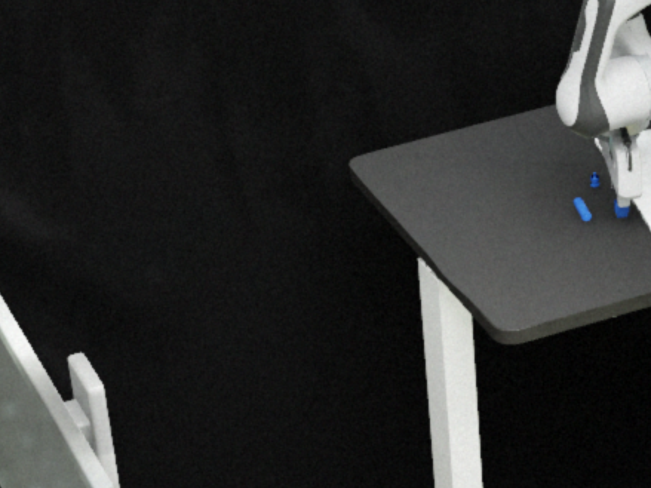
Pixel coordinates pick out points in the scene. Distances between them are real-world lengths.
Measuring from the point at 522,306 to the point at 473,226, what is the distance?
24.4 cm

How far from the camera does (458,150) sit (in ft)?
12.145

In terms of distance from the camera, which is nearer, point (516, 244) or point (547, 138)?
point (516, 244)

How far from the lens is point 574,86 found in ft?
10.532

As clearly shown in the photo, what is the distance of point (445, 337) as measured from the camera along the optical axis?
3495mm

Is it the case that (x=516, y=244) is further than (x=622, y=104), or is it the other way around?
(x=516, y=244)

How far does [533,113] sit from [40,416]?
1.568 meters

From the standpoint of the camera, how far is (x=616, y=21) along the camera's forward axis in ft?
10.280

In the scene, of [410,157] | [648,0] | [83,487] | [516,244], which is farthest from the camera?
[410,157]

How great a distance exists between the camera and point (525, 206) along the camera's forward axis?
352.5 centimetres

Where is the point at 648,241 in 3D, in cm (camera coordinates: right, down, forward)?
(47.2, -0.4, 340.6)

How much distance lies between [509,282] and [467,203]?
245 mm

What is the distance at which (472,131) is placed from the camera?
3755mm

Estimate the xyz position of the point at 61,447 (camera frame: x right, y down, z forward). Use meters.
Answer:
(-0.267, 0.205, 2.342)

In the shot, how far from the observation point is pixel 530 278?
3.344m

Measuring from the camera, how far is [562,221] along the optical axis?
3.477 meters
